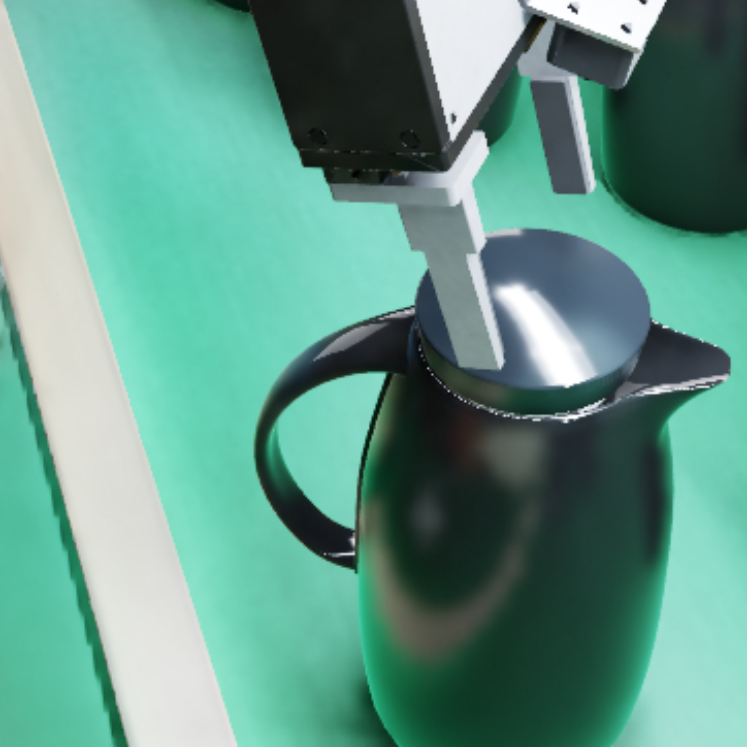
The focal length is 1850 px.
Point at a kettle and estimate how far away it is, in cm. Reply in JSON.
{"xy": [479, 630], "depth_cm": 64.1}
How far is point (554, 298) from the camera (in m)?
0.608
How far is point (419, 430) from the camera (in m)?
0.613
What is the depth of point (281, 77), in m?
0.475
